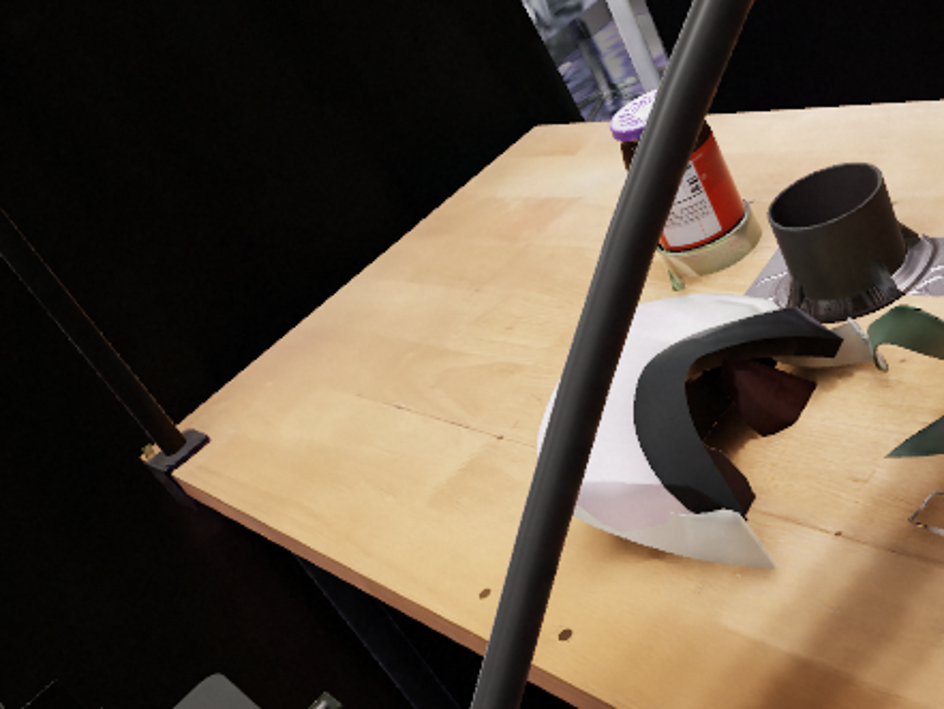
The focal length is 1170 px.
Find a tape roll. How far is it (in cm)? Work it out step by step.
Position in the image: (707, 258)
Edges: (667, 269), (759, 221)
Size in pixels = sqrt((759 - 667)^2 + (269 - 221)^2) = 104 px
Real size: about 8.1 cm
Distance from the camera = focal length * real size / size in pixels = 1170 * 8.1 / 104 = 91.1 cm
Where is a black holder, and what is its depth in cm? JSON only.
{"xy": [827, 258], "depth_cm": 76.5}
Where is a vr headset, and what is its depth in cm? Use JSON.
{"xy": [658, 502], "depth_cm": 64.5}
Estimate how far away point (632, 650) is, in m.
0.625
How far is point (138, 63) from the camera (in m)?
1.137
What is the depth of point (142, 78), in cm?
114.1
